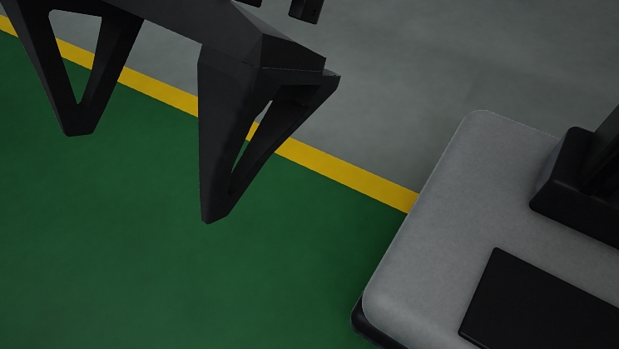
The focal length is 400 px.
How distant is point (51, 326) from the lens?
773 mm

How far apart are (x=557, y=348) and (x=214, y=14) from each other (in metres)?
0.600

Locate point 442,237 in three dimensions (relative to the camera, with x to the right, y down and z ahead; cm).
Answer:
(20.7, 9.8, 61.7)

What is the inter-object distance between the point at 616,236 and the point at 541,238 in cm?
9.5

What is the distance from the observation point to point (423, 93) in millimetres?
1071

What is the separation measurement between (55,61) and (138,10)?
7.9 centimetres

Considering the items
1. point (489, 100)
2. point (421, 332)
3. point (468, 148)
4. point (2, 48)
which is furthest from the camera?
point (2, 48)

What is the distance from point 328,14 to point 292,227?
29.99 inches

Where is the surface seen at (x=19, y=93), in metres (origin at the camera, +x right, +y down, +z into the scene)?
(-0.834, -0.232, 1.139)

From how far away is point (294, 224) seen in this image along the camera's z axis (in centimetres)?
87.2

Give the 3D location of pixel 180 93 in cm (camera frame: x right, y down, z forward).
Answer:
(-36.3, -22.6, 111.1)

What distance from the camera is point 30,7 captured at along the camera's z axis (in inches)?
6.29

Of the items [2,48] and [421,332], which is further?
[2,48]

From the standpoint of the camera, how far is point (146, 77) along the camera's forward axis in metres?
1.155

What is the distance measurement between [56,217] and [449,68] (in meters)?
1.076

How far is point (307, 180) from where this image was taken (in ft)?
3.065

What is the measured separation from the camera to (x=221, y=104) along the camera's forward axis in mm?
121

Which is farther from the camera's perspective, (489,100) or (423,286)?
(489,100)

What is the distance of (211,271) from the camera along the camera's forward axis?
2.694 feet

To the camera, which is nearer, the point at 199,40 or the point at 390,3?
the point at 199,40

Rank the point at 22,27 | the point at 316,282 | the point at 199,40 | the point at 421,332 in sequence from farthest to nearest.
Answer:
the point at 316,282
the point at 421,332
the point at 22,27
the point at 199,40

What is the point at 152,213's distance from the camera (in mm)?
902

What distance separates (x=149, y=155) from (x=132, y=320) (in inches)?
15.92
